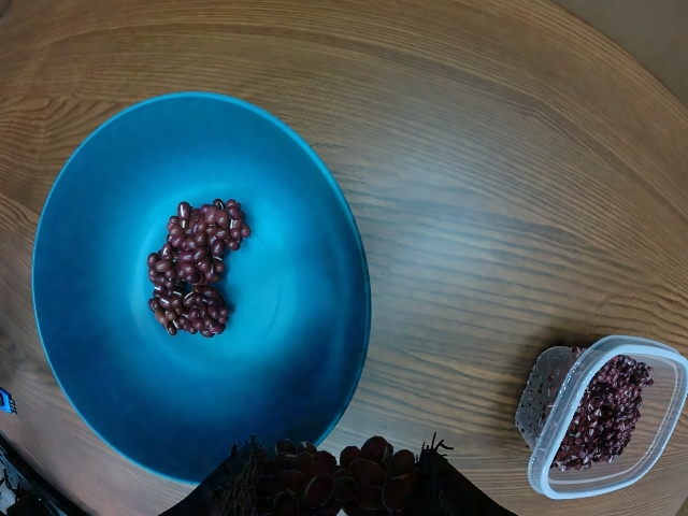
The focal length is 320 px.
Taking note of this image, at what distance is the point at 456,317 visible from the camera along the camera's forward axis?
206 mm

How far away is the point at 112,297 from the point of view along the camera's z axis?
0.508 ft

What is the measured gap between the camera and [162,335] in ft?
0.548

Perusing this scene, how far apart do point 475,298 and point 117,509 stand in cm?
43.9

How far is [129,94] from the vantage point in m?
0.209

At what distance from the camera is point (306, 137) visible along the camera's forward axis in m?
0.207

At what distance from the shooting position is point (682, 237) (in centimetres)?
20.1

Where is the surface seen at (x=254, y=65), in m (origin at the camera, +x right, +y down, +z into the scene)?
(-0.070, -0.151, 0.208)

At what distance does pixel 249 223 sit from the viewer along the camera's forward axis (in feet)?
0.544

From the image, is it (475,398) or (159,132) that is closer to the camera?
(159,132)

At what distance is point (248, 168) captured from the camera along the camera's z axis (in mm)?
153

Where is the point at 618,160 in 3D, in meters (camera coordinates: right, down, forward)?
(0.254, -0.090, 0.203)

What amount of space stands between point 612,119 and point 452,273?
23.2cm

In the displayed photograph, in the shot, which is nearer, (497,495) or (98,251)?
(98,251)

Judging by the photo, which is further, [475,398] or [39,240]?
[475,398]

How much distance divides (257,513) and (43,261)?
0.154 m

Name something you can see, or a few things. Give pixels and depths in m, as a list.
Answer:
- clear plastic container [559, 363]: 0.171 m

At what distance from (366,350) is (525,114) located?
22.5cm
